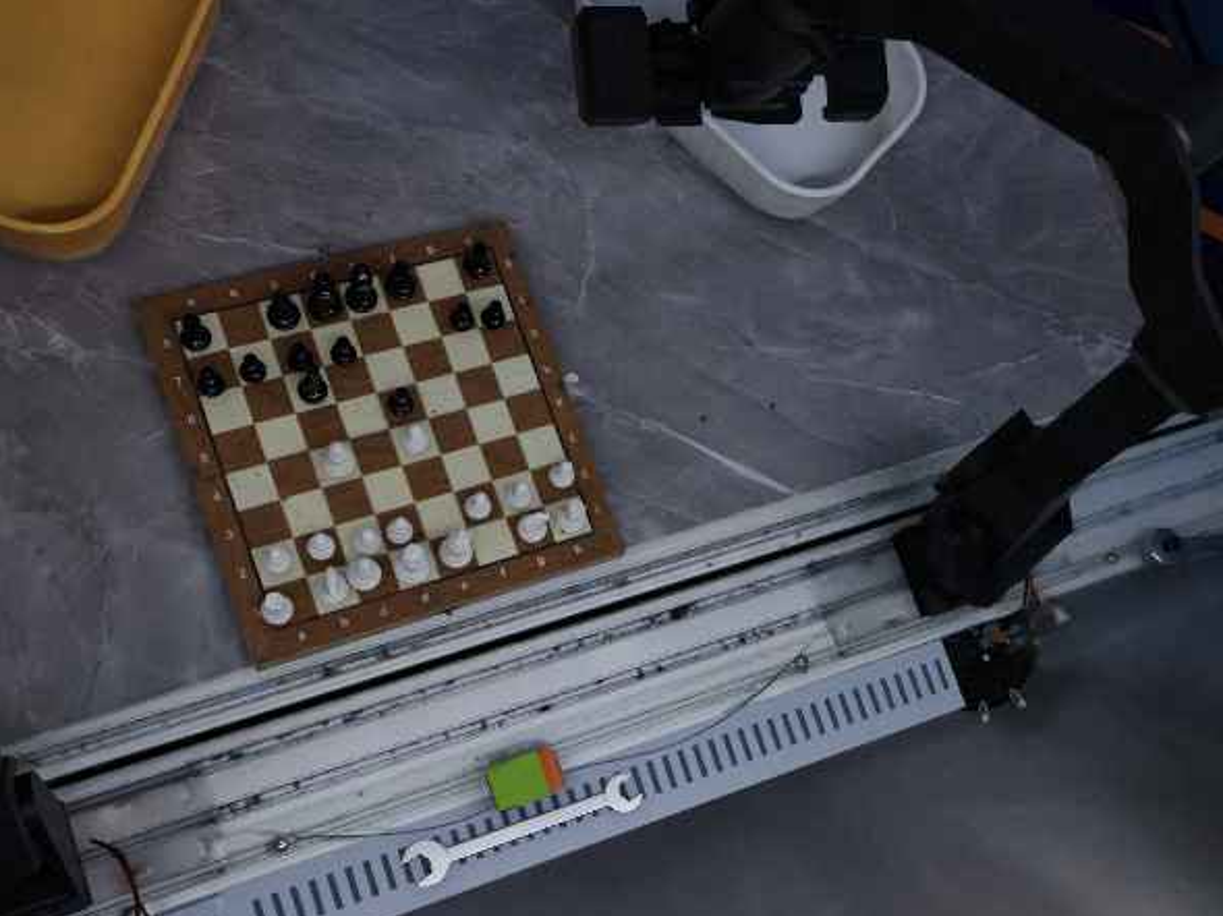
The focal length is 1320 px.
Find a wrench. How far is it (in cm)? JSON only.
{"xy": [602, 798], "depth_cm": 83.4}
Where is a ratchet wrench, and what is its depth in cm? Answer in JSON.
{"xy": [1157, 554], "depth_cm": 96.4}
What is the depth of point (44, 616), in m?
0.776
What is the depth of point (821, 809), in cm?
88.3
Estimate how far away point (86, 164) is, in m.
0.833
